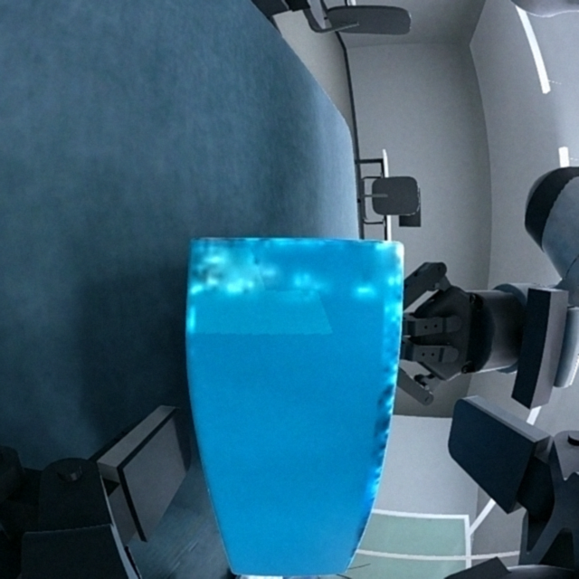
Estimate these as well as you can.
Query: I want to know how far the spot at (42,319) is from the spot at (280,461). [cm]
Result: 8.8 centimetres.
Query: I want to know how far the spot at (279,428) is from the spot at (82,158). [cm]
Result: 11.2 centimetres.
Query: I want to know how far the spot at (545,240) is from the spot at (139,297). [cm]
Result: 34.4 centimetres.
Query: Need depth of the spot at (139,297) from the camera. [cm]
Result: 11.2 centimetres.
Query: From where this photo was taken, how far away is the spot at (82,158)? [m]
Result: 0.078 metres.
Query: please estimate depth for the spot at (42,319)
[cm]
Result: 7.0 centimetres.
